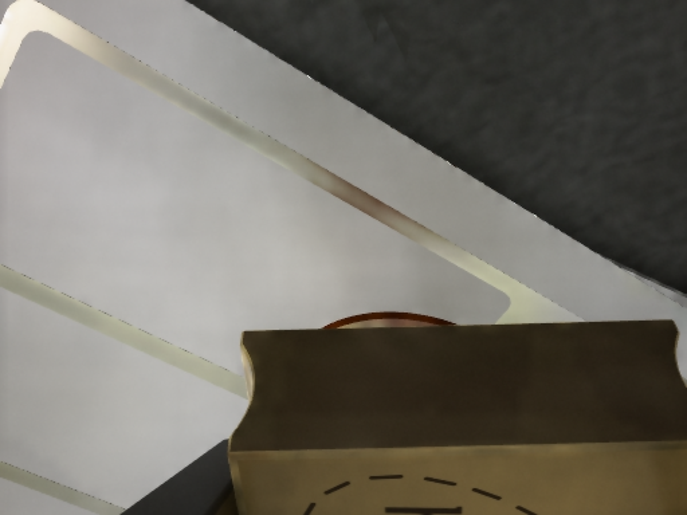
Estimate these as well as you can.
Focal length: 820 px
Check whether the spot at pixel 110,83 lies at a greater depth than the spot at pixel 160,362. Reply YES or NO.
NO
How far does the camera sit from the spot at pixel 515,184?
14.8 cm
Please give distance of the spot at pixel 110,83 from the spot at pixel 515,184.
7.2 cm
I'd like to know the distance between the spot at pixel 160,362 and the spot at pixel 344,231.
4.8 cm
How much distance separates the camera from the spot at pixel 160,345?
16.1 cm
